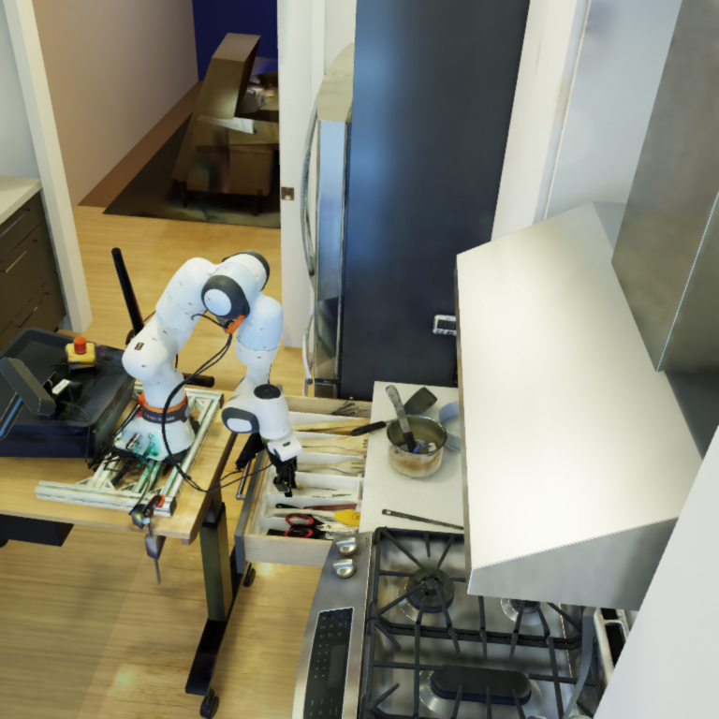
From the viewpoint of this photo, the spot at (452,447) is 2.20m away.
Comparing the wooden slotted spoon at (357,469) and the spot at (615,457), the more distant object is the wooden slotted spoon at (357,469).
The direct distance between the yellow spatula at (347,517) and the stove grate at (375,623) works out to 0.47m.
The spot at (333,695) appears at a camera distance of 1.55m.
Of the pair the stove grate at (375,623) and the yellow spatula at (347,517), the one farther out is the yellow spatula.
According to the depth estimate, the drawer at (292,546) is 2.00m from the camera.
